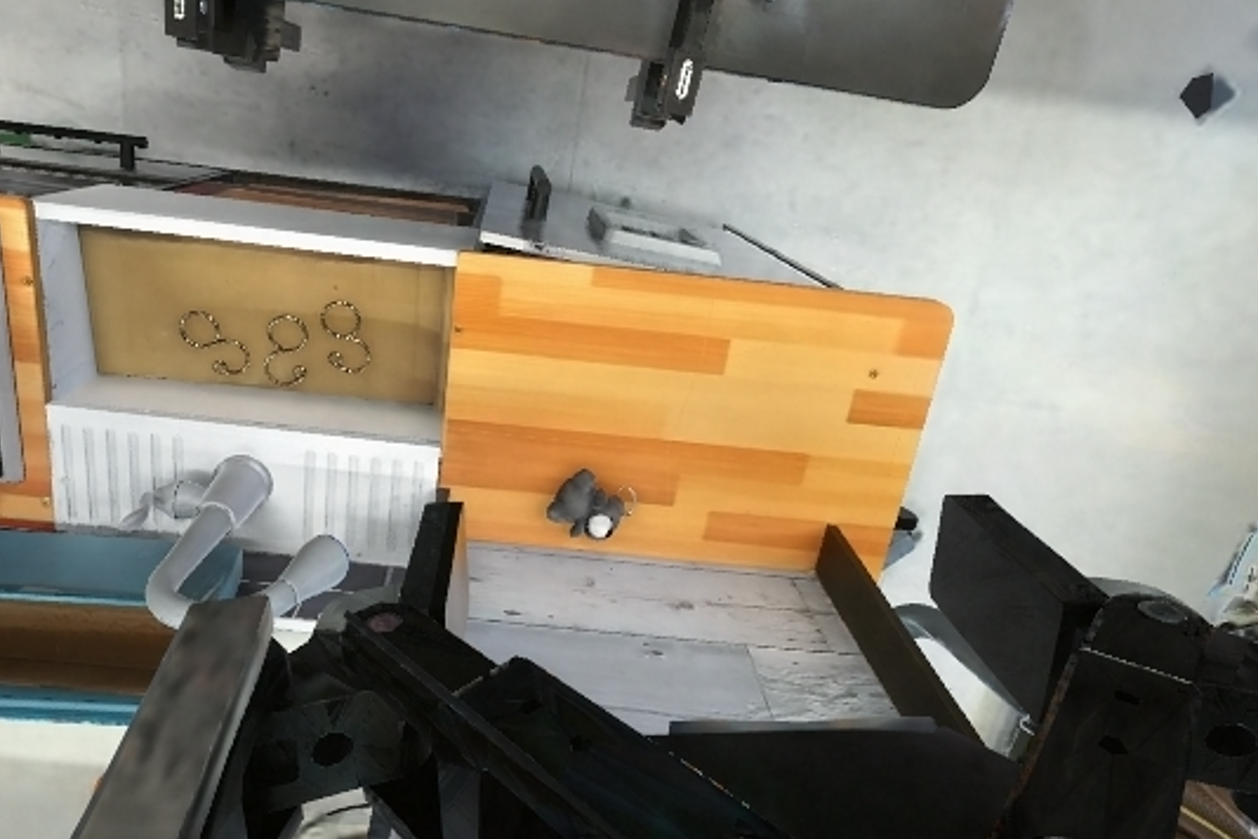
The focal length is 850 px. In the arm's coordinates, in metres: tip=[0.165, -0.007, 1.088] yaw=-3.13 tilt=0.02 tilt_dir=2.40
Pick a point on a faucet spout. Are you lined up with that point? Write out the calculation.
Faucet spout: pixel (168, 599)
Going straight down, the gripper lands at: (541, 163)
Gap right in the image: about -0.255 m
Gap up in the image: about -0.204 m
Image right, in the arm's axes = (cos(yaw), sin(yaw)) = (cos(-3.13), sin(-3.13)) = (-1.000, -0.012)
Image up, in the arm's axes = (-sin(yaw), cos(yaw)) = (0.012, -1.000)
Move = gap right * image right + gap up * image up = -0.255 * (-1.000, -0.012) + (-0.204) * (0.012, -1.000) = (0.253, 0.207) m
New position = tip + move = (0.165, -0.007) + (0.253, 0.207) = (0.418, 0.200) m
Distance to move = sqrt(0.253^2 + 0.207^2) = 0.327 m
Lined up (within 0.02 m)? 0.327 >= 0.02, so no
